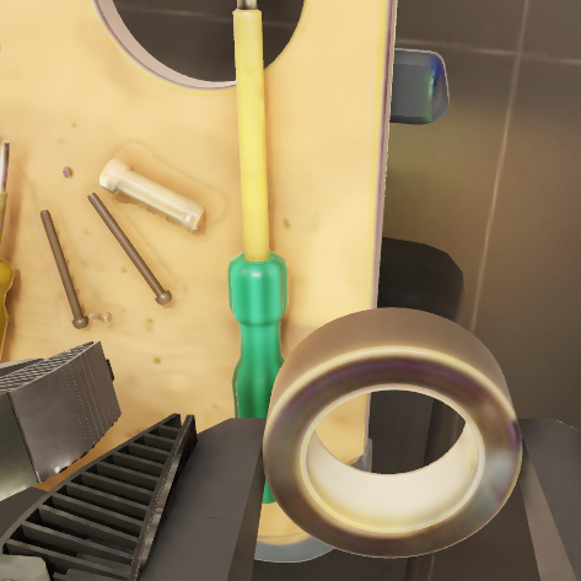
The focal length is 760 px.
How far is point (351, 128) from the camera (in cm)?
27.5
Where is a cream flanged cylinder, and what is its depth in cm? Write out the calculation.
Position in the image: (152, 197)
Opposite edges: (103, 170), (202, 219)
Apparent size = √((202 - 103)² + (219 - 170)²) = 110 px
Real size ≈ 4.1 cm
Distance = focal length · real size / apparent size = 760 · 4.1 / 110 = 28.3 cm
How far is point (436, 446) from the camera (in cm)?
66.6
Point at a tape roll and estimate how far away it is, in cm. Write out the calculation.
Position in the image: (324, 371)
Opposite edges: (264, 432), (520, 432)
Apparent size = 520 - 264 = 256 px
Real size ≈ 5.4 cm
Distance = focal length · real size / apparent size = 760 · 5.4 / 256 = 16.0 cm
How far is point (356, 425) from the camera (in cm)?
33.1
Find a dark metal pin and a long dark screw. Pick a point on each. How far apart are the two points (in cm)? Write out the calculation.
Dark metal pin: pixel (49, 229), depth ≈ 31.4 cm
Long dark screw: pixel (107, 216), depth ≈ 30.7 cm
Offset in the image plane ≈ 2.7 cm
Depth offset = 31.4 - 30.7 = 0.7 cm
Distance = √(offset in the image plane² + depth offset²) = √(2.7² + 0.7²) = 2.8 cm
